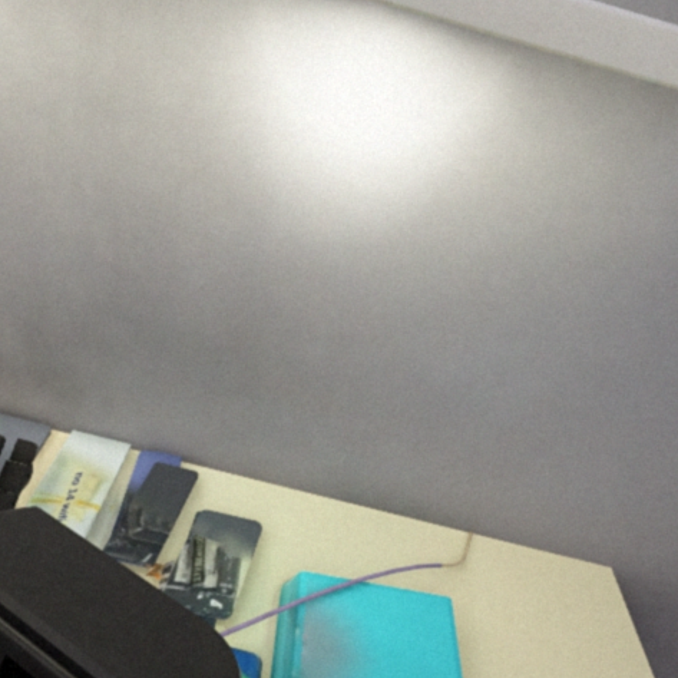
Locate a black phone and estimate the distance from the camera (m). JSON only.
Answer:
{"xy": [192, 585], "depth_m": 0.480}

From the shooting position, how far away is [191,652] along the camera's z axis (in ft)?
0.745

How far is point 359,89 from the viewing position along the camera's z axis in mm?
355

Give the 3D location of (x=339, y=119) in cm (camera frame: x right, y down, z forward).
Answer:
(-0.3, -15.3, 36.6)

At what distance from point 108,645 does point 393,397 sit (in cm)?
36.3

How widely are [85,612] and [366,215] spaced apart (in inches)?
12.74

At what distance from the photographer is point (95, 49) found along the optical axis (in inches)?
13.33

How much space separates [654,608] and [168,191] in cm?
82.8

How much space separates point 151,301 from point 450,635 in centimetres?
42.9

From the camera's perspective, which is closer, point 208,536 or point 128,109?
point 128,109

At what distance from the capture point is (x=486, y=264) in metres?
0.433

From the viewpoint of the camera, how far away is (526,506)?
62.3 cm

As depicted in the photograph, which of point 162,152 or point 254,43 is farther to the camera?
point 162,152

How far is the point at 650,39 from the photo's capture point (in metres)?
0.249

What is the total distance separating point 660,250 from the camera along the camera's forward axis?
423 millimetres

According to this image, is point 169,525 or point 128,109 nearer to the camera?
point 128,109

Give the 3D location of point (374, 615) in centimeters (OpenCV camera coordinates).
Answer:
(3.1, 26.6, 48.5)

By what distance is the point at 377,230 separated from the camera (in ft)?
1.364
